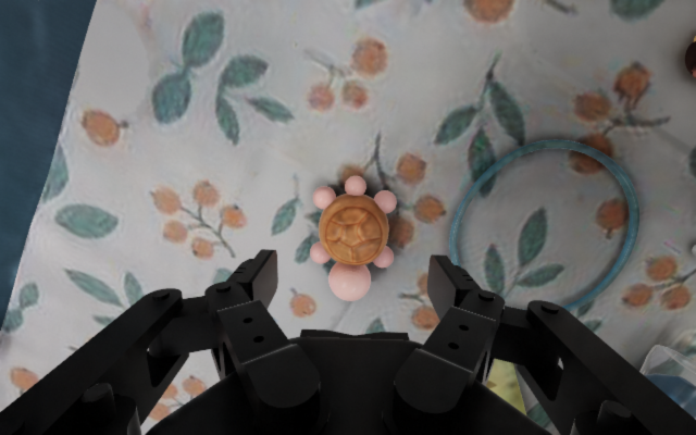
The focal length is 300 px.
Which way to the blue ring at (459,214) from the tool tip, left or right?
Right.
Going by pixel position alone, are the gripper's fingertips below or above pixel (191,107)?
Below.
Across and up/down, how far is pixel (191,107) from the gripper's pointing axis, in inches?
4.3 inches to the left / 3.3 inches up.
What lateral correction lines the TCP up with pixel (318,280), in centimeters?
2.7 centimeters to the left.
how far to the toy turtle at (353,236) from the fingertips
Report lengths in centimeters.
4.4 centimeters.
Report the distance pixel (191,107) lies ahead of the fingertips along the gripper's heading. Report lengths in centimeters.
7.5 centimeters.
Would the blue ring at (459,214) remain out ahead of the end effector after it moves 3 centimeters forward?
Yes.
